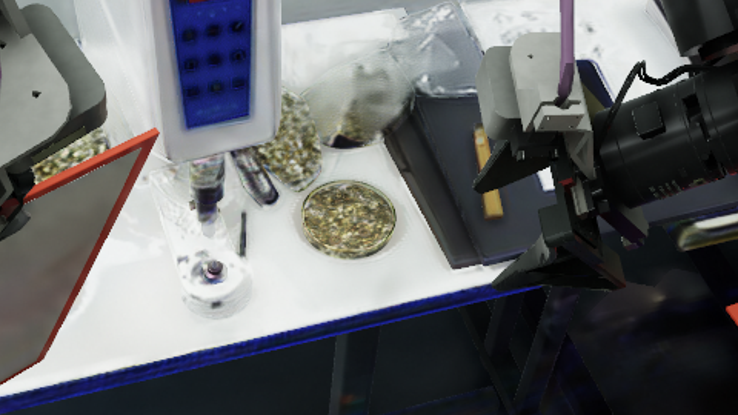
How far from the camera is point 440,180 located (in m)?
1.060

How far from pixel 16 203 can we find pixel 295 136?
0.684 metres

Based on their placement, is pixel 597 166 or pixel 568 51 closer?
pixel 568 51

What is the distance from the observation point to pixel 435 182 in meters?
1.058

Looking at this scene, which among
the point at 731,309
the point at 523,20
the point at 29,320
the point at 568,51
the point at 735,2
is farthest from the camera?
the point at 523,20

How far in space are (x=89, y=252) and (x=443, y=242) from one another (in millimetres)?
431

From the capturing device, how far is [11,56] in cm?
35.3

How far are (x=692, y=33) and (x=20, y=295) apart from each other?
0.397 metres

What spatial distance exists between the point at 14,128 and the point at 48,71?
0.022 metres

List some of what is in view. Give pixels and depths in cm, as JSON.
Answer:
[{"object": "dark grey slab", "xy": [448, 234], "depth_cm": 101.4}, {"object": "crumpled clear plastic bag", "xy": [443, 62], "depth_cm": 113.9}]

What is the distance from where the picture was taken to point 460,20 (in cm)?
120.0

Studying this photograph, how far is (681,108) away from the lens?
0.564 m

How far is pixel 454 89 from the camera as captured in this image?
111.9cm

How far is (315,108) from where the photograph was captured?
1.097 metres

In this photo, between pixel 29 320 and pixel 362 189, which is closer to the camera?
pixel 29 320

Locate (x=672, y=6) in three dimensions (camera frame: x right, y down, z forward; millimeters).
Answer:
(159, -105, 569)

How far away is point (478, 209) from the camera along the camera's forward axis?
3.364 feet

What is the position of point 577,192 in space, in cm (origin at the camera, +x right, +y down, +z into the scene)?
(10.8, -0.8, 56.3)
